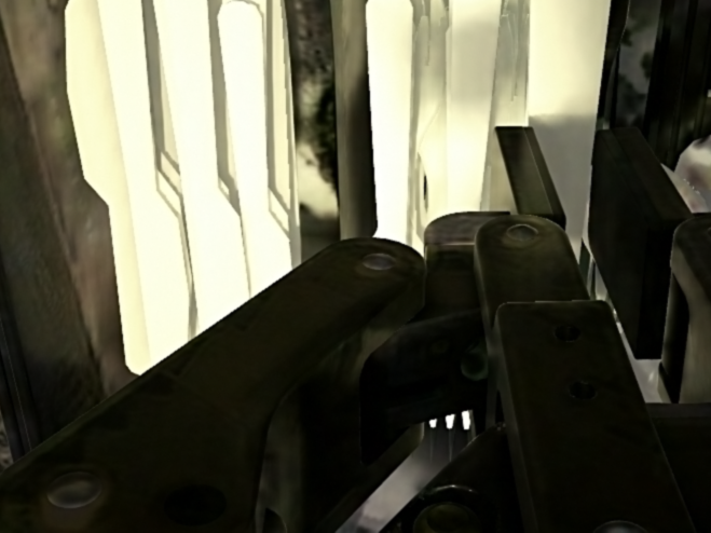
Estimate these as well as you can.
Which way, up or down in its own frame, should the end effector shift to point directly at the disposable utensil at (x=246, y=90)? down
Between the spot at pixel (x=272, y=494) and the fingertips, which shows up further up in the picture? the fingertips
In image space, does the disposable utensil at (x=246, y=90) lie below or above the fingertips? above
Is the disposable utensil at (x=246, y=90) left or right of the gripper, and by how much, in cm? left: 7.0 cm
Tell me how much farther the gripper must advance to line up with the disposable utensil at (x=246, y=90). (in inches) roughly 5.1 in
